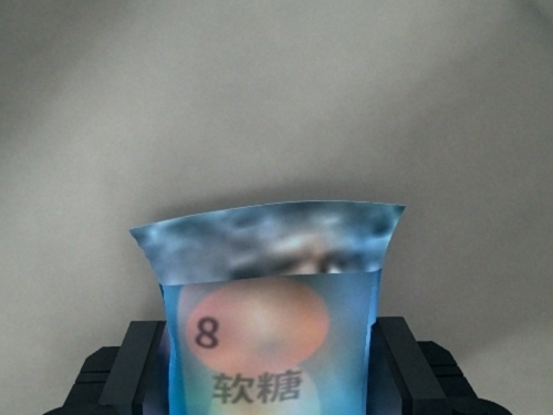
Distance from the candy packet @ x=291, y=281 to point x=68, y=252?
4.3 cm

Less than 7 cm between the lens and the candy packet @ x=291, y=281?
No

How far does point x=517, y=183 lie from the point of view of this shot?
That's 15.2 cm.

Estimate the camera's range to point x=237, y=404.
Close to 15.0 cm.

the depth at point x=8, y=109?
Somewhere near 14.3 cm.

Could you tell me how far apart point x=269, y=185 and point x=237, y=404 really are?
4.0 cm

